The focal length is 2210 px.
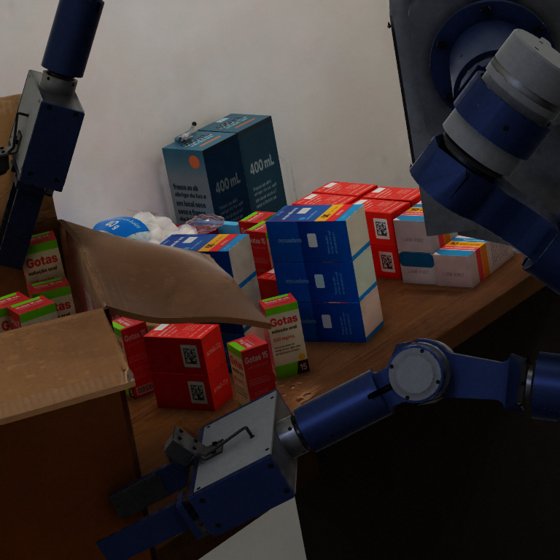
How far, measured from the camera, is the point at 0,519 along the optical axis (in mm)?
2049

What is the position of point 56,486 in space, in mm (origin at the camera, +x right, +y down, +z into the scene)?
(-208, 192, 2053)

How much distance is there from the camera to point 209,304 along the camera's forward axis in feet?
6.824

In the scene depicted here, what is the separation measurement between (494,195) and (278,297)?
2.212 ft

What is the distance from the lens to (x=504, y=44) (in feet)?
6.142

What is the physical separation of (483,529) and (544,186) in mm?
964

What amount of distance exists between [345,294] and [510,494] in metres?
0.517

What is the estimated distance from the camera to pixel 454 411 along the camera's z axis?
2968mm

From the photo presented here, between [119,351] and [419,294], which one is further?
[419,294]

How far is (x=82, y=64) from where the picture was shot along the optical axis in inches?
86.52

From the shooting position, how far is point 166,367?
2491 mm

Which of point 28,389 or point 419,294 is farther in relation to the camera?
point 419,294

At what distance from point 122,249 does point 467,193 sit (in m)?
0.469

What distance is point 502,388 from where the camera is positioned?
1.956 meters

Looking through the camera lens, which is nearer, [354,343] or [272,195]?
[354,343]

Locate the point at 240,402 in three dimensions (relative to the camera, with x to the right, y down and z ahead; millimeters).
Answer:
(-44, 135, 2448)

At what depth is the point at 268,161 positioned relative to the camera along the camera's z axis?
9.814 feet
